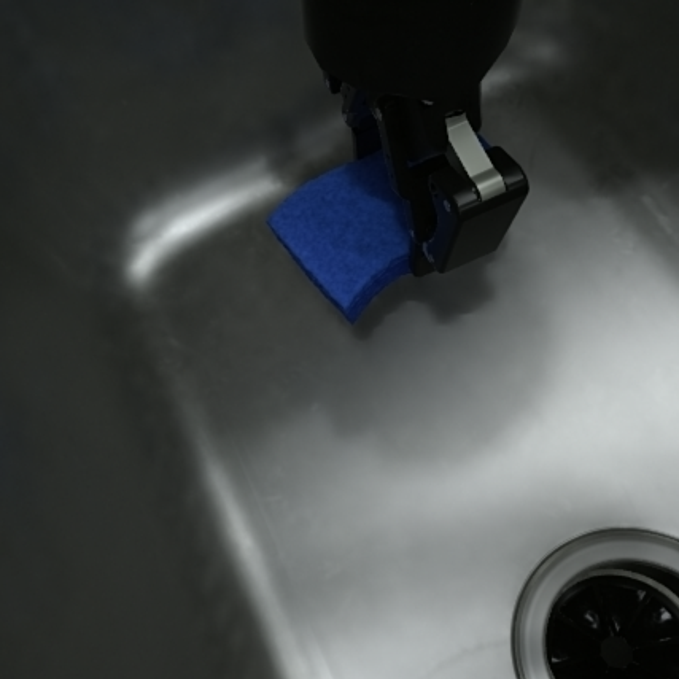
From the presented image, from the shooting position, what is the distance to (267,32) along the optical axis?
38.4cm

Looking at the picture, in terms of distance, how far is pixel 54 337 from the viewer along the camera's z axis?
0.33m

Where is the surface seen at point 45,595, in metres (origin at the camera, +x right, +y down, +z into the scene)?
(-0.098, 0.085, 0.209)

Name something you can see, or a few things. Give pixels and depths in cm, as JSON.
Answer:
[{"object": "blue sponge", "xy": [355, 215], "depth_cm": 33.7}]

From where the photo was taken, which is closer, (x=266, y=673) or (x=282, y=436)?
(x=266, y=673)

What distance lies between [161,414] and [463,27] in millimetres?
262

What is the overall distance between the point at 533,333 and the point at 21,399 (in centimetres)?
27.4

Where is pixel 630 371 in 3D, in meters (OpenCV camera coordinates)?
(0.156, 0.018, 0.375)

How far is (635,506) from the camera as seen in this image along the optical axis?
352mm

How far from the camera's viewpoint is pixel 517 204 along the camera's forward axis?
246 mm

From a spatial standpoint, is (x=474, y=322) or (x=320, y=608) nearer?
(x=320, y=608)

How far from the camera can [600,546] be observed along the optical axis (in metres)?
0.35

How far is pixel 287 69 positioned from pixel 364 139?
0.347 ft

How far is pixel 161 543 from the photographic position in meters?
0.32

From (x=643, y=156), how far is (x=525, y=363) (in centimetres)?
14.8

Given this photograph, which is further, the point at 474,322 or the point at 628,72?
the point at 628,72

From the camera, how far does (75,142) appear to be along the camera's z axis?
0.37 meters

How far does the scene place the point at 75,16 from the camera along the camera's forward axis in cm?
32.5
